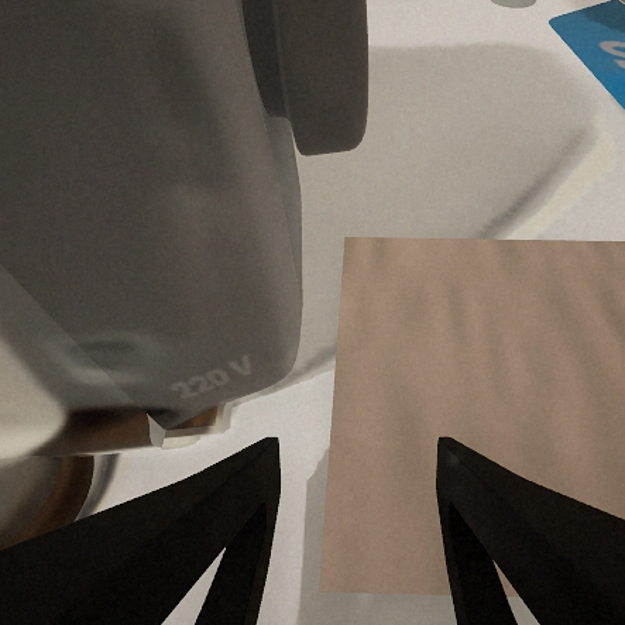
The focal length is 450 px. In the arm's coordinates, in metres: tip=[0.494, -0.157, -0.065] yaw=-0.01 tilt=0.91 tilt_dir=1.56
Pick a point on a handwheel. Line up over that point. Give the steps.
Handwheel: at (330, 26)
Going straight down, the gripper lands at: (359, 479)
Offset right in the image ≈ -0.006 m
Offset up in the image ≈ 0.068 m
Image right, in the arm's axes = (cos(yaw), sin(yaw)) = (cos(-0.01), sin(-0.01)) = (1.000, -0.010)
Image up, in the arm's axes = (-sin(yaw), cos(yaw)) = (0.010, 1.000)
Move = offset right * image right + offset up * image up = -0.006 * (1.000, -0.010) + 0.068 * (0.010, 1.000) = (-0.005, 0.068) m
Goal = tip + move = (0.494, -0.157) + (-0.005, 0.068) = (0.489, -0.089) m
Distance to move = sqrt((-0.005)^2 + 0.068^2) = 0.068 m
Lined up already (within 0.02 m)? 0.068 >= 0.02, so no
